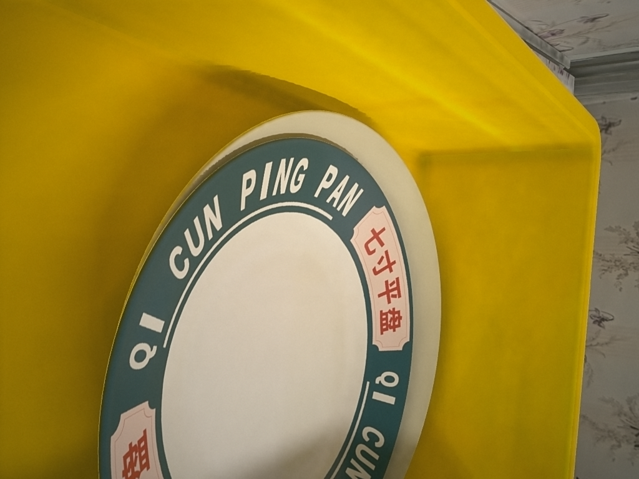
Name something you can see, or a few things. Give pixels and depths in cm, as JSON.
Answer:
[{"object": "white plate", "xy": [322, 354], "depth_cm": 24.9}]

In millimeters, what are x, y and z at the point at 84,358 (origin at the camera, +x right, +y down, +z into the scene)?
(-73, 37, 171)

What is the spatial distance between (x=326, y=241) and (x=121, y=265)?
94mm

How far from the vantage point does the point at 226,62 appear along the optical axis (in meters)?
0.20

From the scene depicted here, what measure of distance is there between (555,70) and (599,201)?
195 millimetres

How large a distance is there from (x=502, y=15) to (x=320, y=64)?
32.5 cm

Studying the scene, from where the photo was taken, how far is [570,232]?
277 mm

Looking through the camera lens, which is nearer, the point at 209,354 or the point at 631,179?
the point at 209,354

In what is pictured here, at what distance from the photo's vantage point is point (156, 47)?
0.18 m

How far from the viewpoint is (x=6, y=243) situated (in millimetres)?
151

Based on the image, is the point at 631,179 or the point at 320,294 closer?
the point at 320,294

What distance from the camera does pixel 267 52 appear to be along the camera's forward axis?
18.4cm

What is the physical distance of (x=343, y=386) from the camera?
26.4 centimetres

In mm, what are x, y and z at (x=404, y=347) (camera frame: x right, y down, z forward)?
(44, 56, 287)

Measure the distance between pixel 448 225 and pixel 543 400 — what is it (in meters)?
0.10

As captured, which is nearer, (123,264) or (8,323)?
(8,323)

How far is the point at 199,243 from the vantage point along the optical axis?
0.575 feet

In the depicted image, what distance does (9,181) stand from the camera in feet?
0.49
